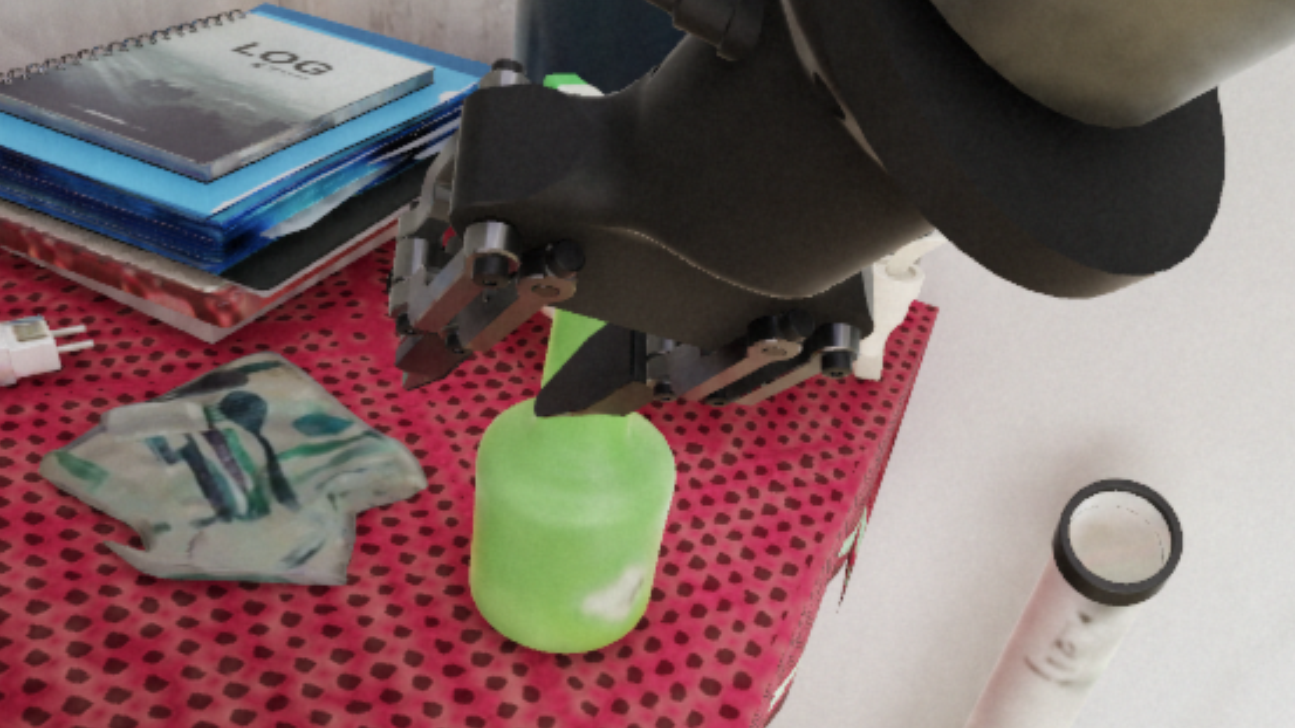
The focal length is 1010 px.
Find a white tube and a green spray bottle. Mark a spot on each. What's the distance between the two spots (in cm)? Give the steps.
White tube: pixel (1043, 689), depth ≈ 80.0 cm
Green spray bottle: pixel (558, 502), depth ≈ 38.3 cm
Difference in the image plane ≈ 40.3 cm
Depth difference = 80.0 − 38.3 = 41.7 cm
Straight-line distance = √(difference in the image plane² + depth difference²) = √(40.3² + 41.7²) = 58.0 cm
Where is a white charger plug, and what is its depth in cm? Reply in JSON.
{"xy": [36, 352], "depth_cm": 52.6}
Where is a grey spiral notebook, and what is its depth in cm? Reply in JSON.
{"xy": [209, 73], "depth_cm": 66.5}
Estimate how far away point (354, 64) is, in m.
0.718
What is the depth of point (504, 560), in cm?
40.7
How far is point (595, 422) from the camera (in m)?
0.383
